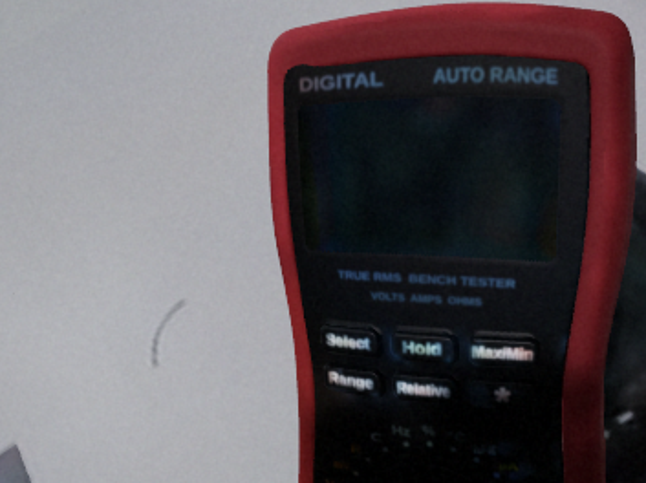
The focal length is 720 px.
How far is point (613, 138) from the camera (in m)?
0.137
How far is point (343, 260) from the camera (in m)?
0.160
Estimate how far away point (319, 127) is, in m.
0.154
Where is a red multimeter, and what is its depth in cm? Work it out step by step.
Position in the image: (412, 463)
Edge pixels: (293, 333), (608, 333)
Span in pixels = 608 - 293 = 315 px
Physical span: about 7.2 cm
Distance = focal length * physical span / span in pixels = 720 * 7.2 / 315 = 16.5 cm
